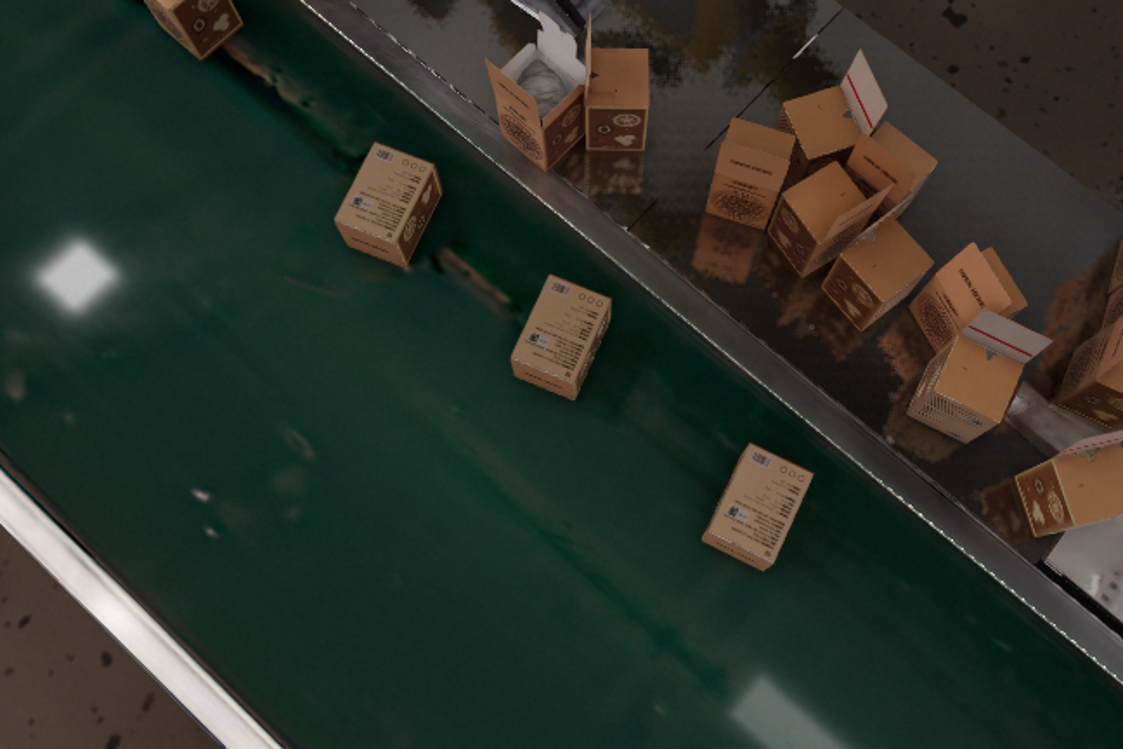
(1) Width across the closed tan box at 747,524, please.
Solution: 0.075 metres.
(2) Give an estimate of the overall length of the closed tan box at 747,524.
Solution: 0.116 metres.
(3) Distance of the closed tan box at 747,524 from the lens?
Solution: 1.065 metres.
